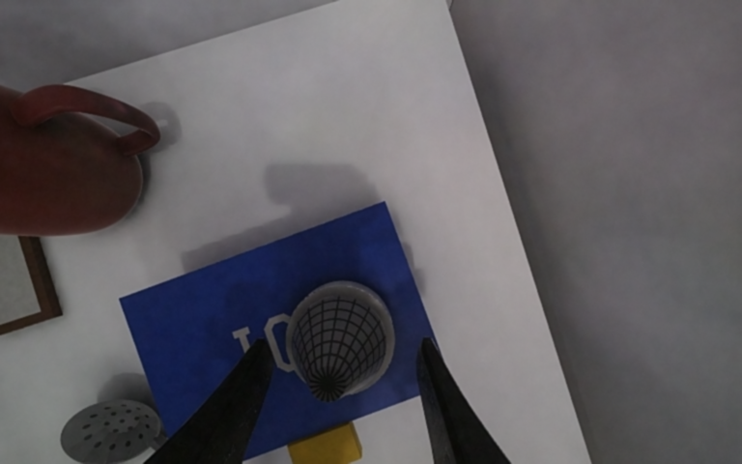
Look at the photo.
offset fingertips→the strainer at <139, 423>, gripper frame, all three axes
Answer:
Left: 17.6 centimeters, down: 12.0 centimeters and forward: 1.3 centimeters.
Which gripper-frame move puts the fingers right at the dark red mug at <78, 155>?
Answer:
Left: 17.0 centimeters, up: 7.9 centimeters and forward: 7.8 centimeters.
Measure the gap from the fingertips to pixel <71, 310>.
Answer:
24.9 centimeters.
